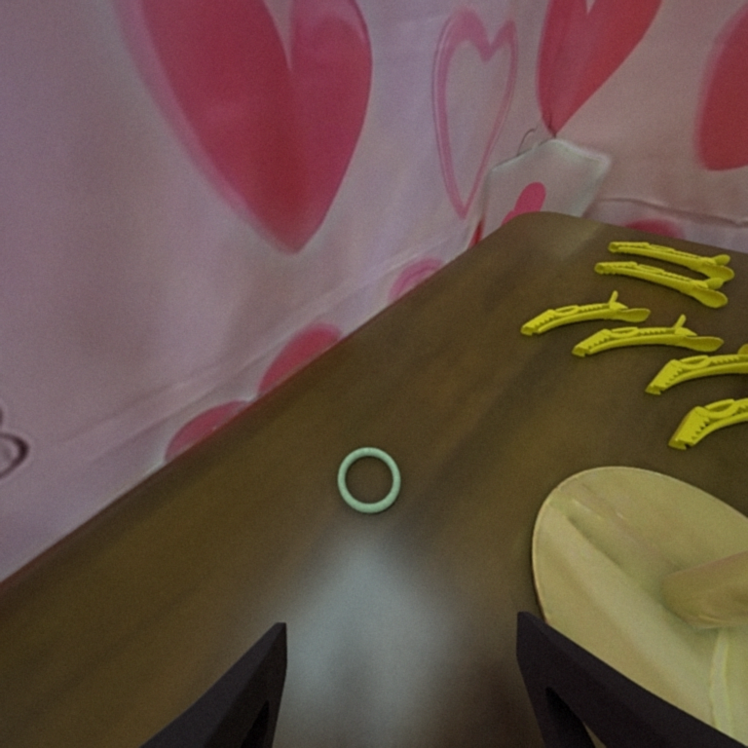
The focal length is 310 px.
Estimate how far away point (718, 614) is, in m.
0.129
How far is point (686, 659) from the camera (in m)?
0.138
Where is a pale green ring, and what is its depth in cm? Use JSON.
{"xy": [394, 471], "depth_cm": 20.5}
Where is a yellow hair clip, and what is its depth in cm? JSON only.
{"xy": [702, 415], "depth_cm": 21.5}
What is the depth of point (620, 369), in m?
0.260
